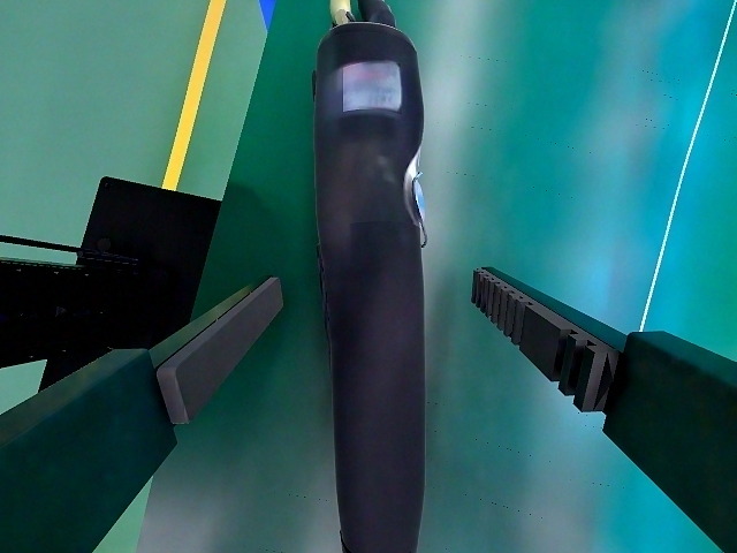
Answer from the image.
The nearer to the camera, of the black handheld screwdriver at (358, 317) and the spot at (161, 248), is the black handheld screwdriver at (358, 317).
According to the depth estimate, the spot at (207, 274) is 5.1 in from the camera.
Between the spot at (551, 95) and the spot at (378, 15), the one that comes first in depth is the spot at (378, 15).
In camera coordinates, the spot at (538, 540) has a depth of 4.7 in.
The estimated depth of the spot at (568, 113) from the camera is 5.3 in.
